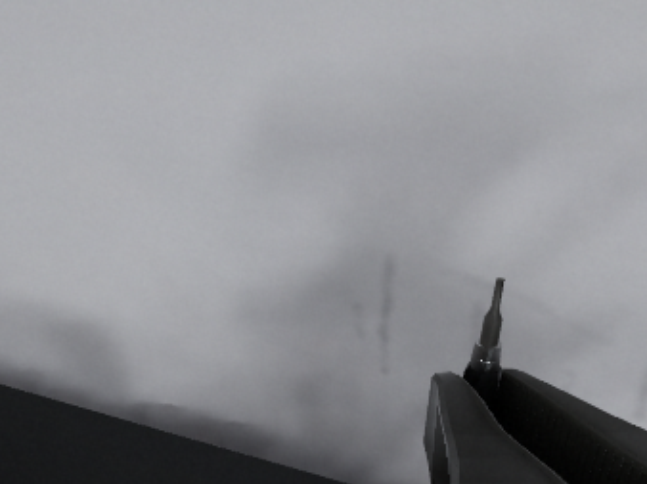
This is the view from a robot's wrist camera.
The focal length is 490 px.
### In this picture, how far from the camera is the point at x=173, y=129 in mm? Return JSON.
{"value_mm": 195}

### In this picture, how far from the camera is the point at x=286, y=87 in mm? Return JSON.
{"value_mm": 175}

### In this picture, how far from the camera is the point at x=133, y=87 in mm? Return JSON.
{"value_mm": 189}

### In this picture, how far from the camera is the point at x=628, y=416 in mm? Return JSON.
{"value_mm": 215}

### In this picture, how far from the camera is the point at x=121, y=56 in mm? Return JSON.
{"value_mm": 184}

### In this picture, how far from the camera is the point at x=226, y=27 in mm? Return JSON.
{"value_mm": 170}

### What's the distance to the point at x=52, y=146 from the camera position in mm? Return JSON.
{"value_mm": 215}

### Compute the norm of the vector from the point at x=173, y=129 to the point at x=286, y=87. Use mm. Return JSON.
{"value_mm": 49}

